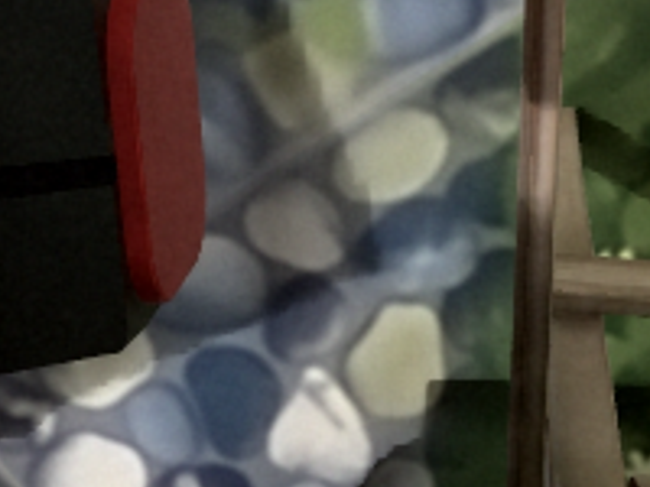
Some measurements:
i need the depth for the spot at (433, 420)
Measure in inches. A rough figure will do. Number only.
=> 22
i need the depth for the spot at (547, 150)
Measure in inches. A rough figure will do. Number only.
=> 11
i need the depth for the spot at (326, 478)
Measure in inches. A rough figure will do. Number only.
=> 23
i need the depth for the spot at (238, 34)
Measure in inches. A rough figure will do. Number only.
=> 21
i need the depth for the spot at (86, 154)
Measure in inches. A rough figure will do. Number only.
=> 5
